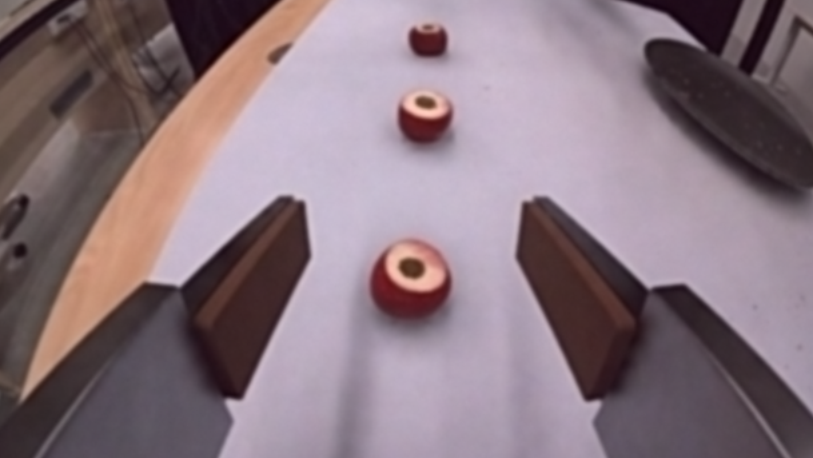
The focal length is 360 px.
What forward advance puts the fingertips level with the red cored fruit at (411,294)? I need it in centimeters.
~2.4cm
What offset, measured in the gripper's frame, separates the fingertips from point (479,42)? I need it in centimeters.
5.7cm to the right, 6.7cm up, 23.7cm forward
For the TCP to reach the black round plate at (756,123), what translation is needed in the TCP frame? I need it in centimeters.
32.1cm to the right, 3.3cm up, 16.2cm forward
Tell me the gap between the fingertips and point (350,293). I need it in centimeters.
~6.5cm
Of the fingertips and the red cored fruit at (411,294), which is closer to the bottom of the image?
the red cored fruit at (411,294)
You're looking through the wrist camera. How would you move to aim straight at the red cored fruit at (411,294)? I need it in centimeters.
0.0cm to the left, 3.4cm down
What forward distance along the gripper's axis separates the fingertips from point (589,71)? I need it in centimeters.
~20.7cm
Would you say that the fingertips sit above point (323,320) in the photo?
yes
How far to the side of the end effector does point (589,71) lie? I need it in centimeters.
14.5cm to the right
